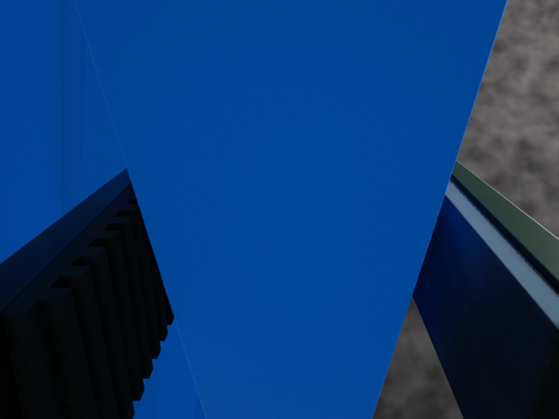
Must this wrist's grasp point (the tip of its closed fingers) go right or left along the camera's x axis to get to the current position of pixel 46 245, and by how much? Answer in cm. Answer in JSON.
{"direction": "left", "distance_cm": 2.8}

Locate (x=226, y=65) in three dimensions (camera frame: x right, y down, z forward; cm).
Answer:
(-0.5, -1.3, 4.1)

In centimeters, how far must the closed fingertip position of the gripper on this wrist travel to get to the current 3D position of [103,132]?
9.3

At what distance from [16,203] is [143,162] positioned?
14.9cm

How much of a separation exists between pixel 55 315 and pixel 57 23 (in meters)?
0.176

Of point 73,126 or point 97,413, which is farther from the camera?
point 73,126

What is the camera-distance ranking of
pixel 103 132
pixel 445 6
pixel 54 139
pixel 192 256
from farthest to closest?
pixel 54 139
pixel 103 132
pixel 192 256
pixel 445 6

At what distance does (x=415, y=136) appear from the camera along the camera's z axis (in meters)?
0.041

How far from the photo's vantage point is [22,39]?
0.540 ft

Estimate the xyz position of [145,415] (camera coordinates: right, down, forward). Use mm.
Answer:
(-47, 73, 158)

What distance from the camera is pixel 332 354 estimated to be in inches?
2.77

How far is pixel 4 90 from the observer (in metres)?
0.161

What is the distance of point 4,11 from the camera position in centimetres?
15.6

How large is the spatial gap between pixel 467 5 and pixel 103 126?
13.6 cm

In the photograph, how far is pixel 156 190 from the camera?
5.5 cm

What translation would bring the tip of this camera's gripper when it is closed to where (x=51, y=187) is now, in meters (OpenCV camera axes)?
(-0.099, -0.011, 0.106)

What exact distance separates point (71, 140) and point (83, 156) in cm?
4.5

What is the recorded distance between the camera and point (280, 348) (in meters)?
0.074

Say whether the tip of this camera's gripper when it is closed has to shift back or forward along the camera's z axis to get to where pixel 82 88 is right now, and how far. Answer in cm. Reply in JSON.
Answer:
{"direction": "forward", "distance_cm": 9.9}

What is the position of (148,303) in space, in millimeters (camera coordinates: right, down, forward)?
(-18, 13, 63)

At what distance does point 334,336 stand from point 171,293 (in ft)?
0.086

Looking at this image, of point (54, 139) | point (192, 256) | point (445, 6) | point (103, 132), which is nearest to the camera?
point (445, 6)

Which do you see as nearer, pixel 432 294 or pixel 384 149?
pixel 384 149

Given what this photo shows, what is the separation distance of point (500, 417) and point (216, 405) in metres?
0.067

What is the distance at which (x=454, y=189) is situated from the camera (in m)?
0.066

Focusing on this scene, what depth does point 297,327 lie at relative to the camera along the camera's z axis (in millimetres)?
68

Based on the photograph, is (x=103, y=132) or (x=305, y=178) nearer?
(x=305, y=178)
